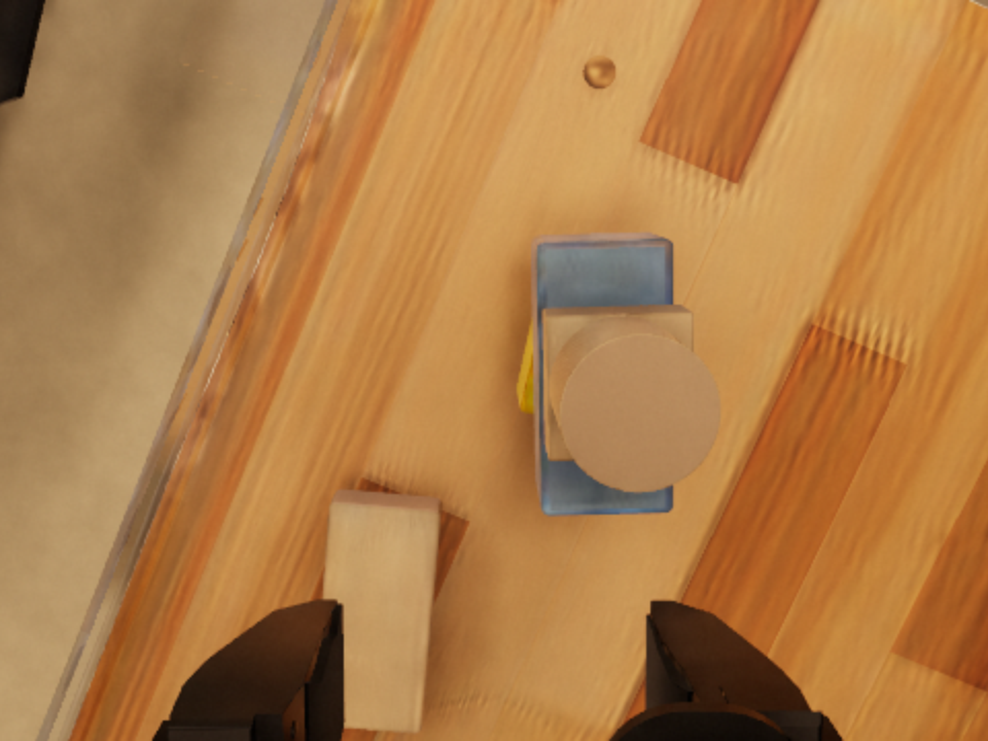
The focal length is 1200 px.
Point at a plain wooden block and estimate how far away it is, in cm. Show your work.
Location: (396, 565)
Edge pixels: (366, 728), (386, 494)
Span in pixels = sqrt((386 - 366)**2 + (728 - 494)**2) = 235 px
Actual span ~ 6.3 cm
Depth = focal length * actual span / span in pixels = 1200 * 6.3 / 235 = 32.2 cm
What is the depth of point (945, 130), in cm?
30.8
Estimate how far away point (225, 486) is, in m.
0.323
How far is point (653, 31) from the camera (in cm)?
30.5
